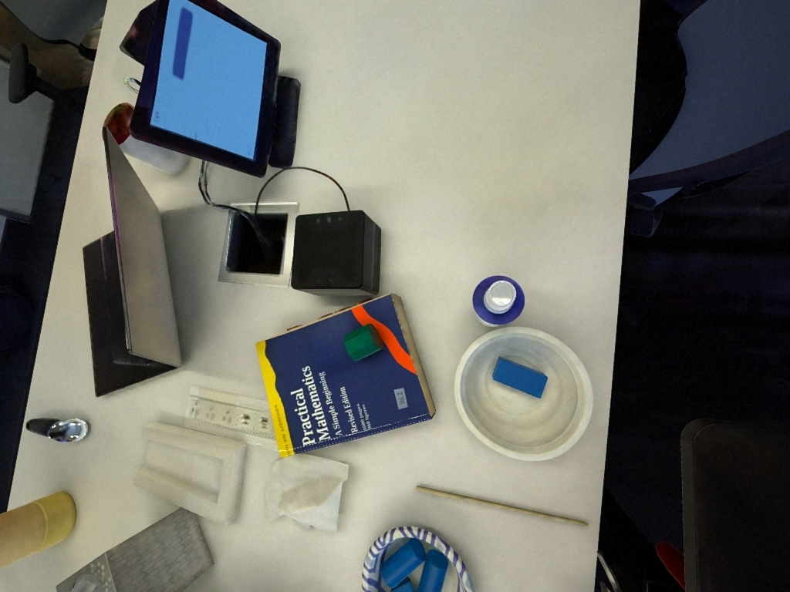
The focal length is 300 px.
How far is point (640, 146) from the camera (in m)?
0.76
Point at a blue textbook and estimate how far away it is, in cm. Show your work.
Location: (339, 385)
Opposite edges: (266, 394), (418, 354)
Size in the image = √((418 − 266)² + (394 − 354)²) = 157 px
Real size ≈ 24.7 cm
Depth = focal length × real size ÷ size in the image = 300 × 24.7 ÷ 157 = 47.2 cm
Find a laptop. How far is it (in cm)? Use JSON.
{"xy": [148, 326], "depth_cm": 43.9}
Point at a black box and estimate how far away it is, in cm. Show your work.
Location: (334, 256)
Opposite edges: (293, 252), (380, 252)
Size in the image = 380 − 293 = 87 px
Real size ≈ 13.6 cm
Depth = focal length × real size ÷ size in the image = 300 × 13.6 ÷ 87 = 46.9 cm
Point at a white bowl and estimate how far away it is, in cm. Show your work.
Location: (557, 426)
Opposite edges: (495, 450), (552, 335)
Size in the image = √((552 − 495)² + (450 − 335)²) = 128 px
Real size ≈ 15.3 cm
Depth = focal length × real size ÷ size in the image = 300 × 15.3 ÷ 128 = 35.9 cm
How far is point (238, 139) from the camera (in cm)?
48.4
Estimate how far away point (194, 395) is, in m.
0.56
